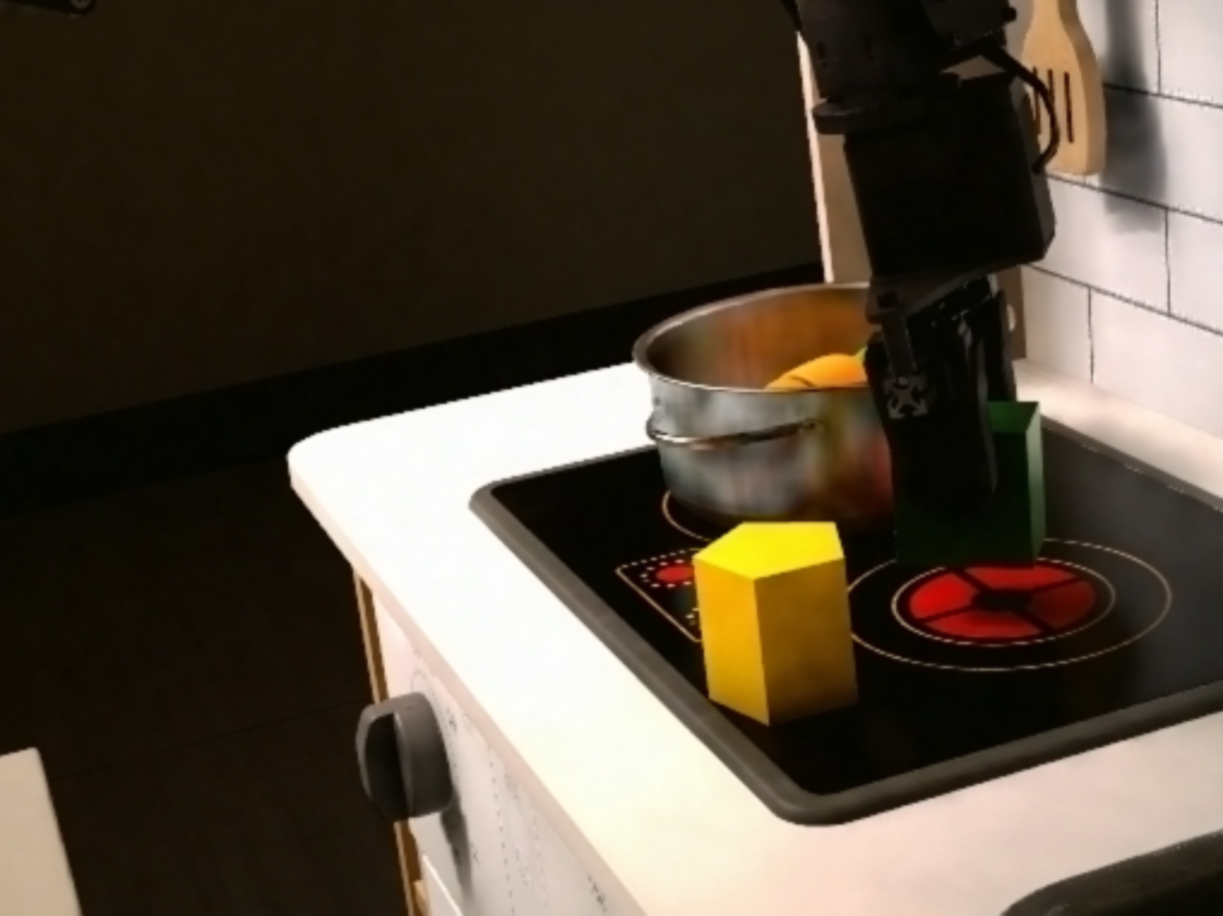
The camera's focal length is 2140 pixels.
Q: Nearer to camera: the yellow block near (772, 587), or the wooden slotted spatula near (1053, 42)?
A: the yellow block
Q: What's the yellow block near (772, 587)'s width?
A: about 0.039 meters
